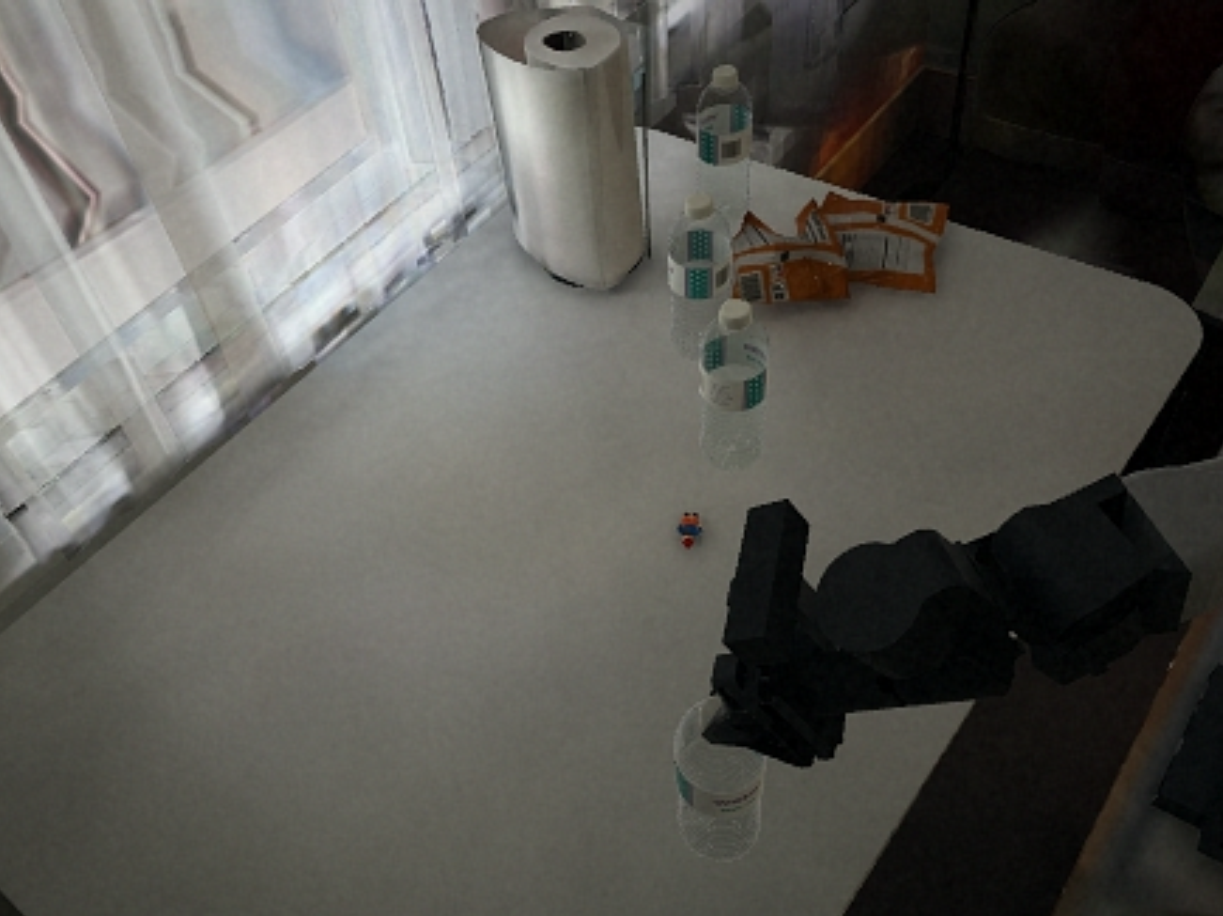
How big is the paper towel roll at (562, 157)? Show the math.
True span ≈ 29.8 cm
Opposite edges: (550, 8), (573, 281)
Span in pixels = √((573 - 550)² + (281 - 8)²) = 274 px
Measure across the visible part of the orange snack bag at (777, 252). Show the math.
True span ≈ 12.3 cm
Opposite edges: (732, 256), (842, 247)
Span in pixels = √((842 - 732)² + (256 - 247)²) = 110 px
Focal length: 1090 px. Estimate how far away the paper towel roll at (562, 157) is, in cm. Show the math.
Depth = focal length × true span / span in pixels = 1090 × 29.8 / 274 = 118.5 cm
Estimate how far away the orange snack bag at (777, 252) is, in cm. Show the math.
Depth = focal length × true span / span in pixels = 1090 × 12.3 / 110 = 121.9 cm
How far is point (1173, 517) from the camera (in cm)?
52.9
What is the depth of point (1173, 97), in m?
1.661
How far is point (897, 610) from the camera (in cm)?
52.0
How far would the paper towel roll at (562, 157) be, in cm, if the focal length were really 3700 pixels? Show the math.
Depth = focal length × true span / span in pixels = 3700 × 29.8 / 274 = 402.4 cm
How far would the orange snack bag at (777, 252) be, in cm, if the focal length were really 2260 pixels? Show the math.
Depth = focal length × true span / span in pixels = 2260 × 12.3 / 110 = 252.7 cm
